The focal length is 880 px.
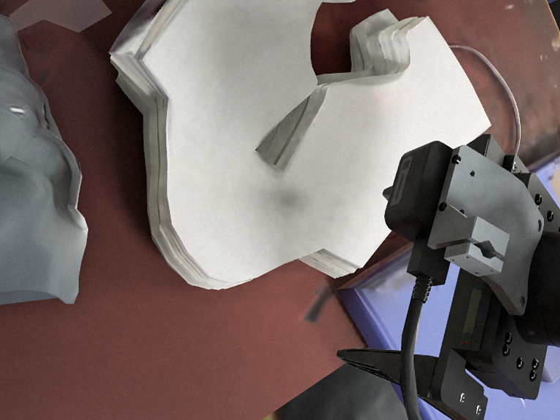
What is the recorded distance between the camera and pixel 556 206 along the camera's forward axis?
469 millimetres

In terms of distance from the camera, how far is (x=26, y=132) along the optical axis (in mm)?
463

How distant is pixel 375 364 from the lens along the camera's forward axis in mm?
454

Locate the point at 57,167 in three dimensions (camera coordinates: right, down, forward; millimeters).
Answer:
(-120, -23, 477)

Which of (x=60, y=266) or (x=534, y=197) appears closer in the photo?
(x=534, y=197)

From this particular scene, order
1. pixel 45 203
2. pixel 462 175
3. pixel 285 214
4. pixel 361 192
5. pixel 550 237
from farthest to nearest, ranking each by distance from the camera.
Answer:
pixel 361 192 → pixel 285 214 → pixel 45 203 → pixel 550 237 → pixel 462 175

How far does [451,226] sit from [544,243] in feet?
0.25

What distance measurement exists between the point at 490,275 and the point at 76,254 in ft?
0.74

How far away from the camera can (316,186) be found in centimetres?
53.8

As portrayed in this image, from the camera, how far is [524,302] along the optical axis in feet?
1.36

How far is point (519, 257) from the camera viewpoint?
40.9 centimetres

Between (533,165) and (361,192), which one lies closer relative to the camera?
(361,192)

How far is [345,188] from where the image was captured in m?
0.55

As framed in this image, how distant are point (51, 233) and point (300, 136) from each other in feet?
0.53

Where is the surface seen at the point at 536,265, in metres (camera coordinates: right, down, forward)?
(0.122, 0.026, 0.420)

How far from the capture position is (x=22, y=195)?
0.45m

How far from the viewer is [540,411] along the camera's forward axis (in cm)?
66.6

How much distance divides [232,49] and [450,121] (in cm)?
17.7

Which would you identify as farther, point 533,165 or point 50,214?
point 533,165

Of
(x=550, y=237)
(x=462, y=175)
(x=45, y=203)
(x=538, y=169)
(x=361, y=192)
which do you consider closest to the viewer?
(x=462, y=175)

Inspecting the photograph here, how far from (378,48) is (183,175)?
0.637ft

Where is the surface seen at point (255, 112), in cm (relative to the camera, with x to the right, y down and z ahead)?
(-1.4, -5.8, 52.1)

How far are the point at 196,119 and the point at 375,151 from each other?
0.13 metres
